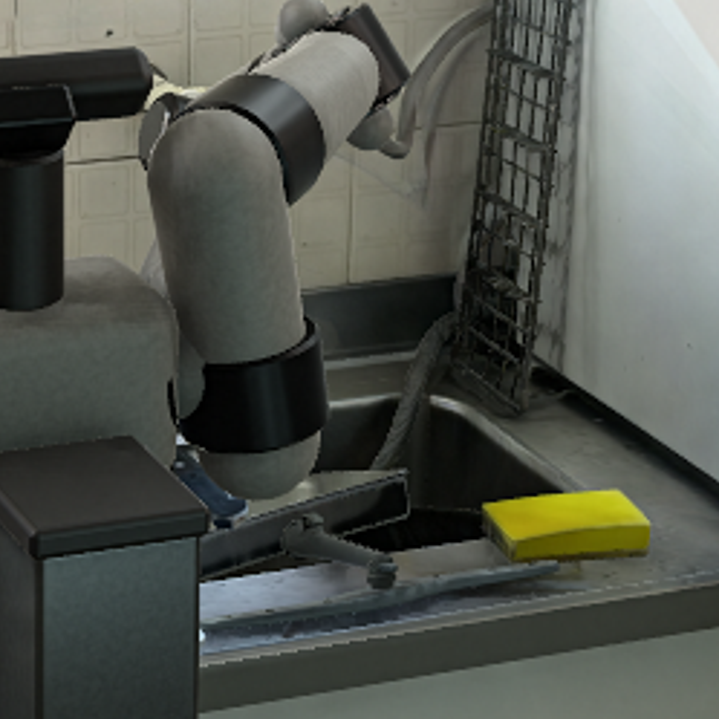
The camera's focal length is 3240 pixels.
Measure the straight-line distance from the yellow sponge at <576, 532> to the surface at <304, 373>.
59 cm.
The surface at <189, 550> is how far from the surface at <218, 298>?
19 cm.
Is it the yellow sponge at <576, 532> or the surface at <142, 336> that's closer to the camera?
The surface at <142, 336>.
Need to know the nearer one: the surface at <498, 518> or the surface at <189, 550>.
The surface at <189, 550>.
